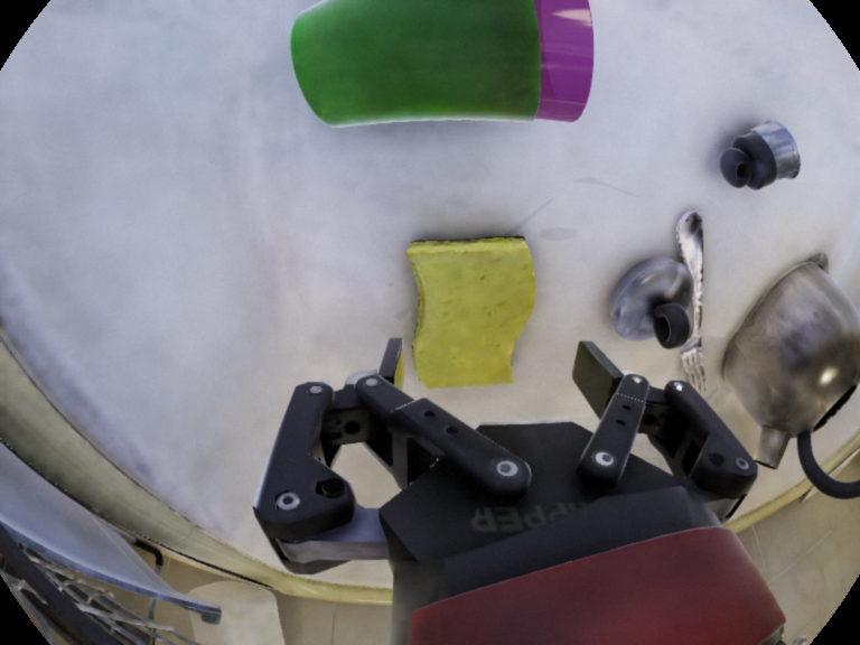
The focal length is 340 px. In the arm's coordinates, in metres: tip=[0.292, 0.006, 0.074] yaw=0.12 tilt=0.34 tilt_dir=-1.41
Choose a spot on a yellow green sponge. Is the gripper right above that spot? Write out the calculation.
Yellow green sponge: pixel (475, 301)
Spot straight below the gripper: (479, 297)
Offset right in the image ≈ -0.002 m
Offset up in the image ≈ -0.004 m
Image right, in the arm's axes = (cos(yaw), sin(yaw)) = (cos(0.12), sin(0.12)) = (0.993, 0.120)
Image up, in the arm's axes = (-sin(yaw), cos(yaw)) = (-0.120, 0.993)
Move = offset right × image right + offset up × image up = -0.002 × (0.993, 0.120) + (-0.004) × (-0.120, 0.993) = (-0.002, -0.004) m
Target = tip + move = (0.292, 0.006) + (-0.002, -0.004) = (0.290, 0.002) m
Length of the move = √((-0.002)² + (-0.004)²) = 0.004 m
Lined up (within 0.02 m)? 0.004 < 0.02, so yes
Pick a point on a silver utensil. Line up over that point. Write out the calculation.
Silver utensil: pixel (694, 227)
Spot straight below the gripper: (479, 297)
Offset right in the image ≈ 0.159 m
Offset up in the image ≈ 0.053 m
Image right, in the arm's axes = (cos(yaw), sin(yaw)) = (cos(0.12), sin(0.12)) = (0.993, 0.120)
Image up, in the arm's axes = (-sin(yaw), cos(yaw)) = (-0.120, 0.993)
Move = offset right × image right + offset up × image up = 0.159 × (0.993, 0.120) + 0.053 × (-0.120, 0.993) = (0.152, 0.072) m
Target = tip + move = (0.292, 0.006) + (0.152, 0.072) = (0.444, 0.078) m
Length of the move = √(0.152² + 0.072²) = 0.168 m
Lined up before the move (within 0.02 m)? 0.168 ≥ 0.02, so no
